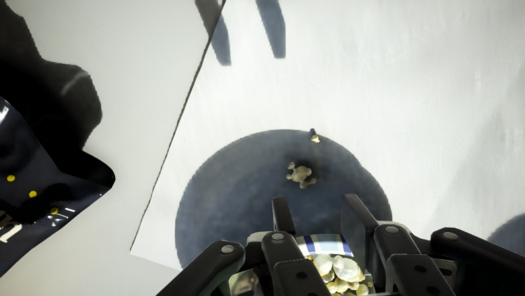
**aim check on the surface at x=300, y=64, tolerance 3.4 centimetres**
no

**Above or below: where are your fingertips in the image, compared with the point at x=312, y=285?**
above

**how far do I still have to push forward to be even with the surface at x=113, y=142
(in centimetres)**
5.4

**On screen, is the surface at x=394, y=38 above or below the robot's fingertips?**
above

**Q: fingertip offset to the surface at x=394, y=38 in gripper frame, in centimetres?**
right: 5.5, up: 8.7 and forward: 5.2

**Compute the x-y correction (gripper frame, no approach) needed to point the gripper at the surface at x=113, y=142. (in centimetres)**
left: 11.7 and up: 2.5

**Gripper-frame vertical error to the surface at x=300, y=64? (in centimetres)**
up: 7.2

